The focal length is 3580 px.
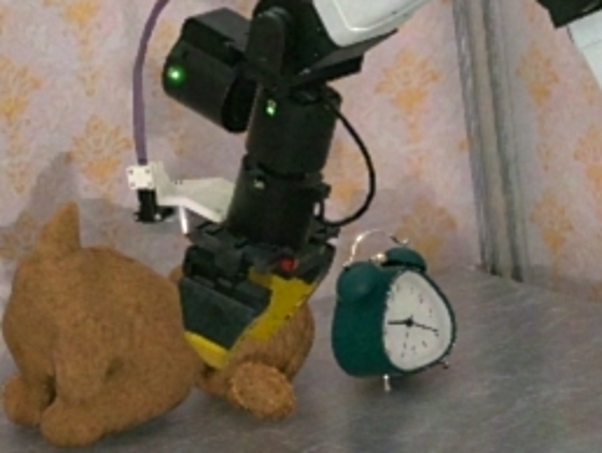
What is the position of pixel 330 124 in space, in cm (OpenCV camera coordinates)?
(1.9, -6.8, 238.6)

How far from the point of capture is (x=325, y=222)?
2415 mm

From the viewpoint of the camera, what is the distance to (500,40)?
2.954 m

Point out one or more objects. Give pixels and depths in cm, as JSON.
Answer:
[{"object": "green alarm clock", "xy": [383, 316], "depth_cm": 260.5}, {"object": "brown teddy bear", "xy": [96, 379], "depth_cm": 255.3}]

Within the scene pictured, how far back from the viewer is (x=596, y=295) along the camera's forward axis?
9.627 ft

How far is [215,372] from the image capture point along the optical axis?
8.649 feet

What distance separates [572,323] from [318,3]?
20.73 inches

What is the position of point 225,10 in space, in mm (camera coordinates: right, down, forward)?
(-52, -147, 2438)

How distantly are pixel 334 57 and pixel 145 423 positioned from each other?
1.306ft

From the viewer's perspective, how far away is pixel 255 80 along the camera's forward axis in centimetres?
236.1

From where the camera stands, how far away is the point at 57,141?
2.796 meters

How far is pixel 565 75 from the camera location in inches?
114.46

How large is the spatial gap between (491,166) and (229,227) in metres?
0.583

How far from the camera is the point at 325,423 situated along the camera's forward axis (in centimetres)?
256.4
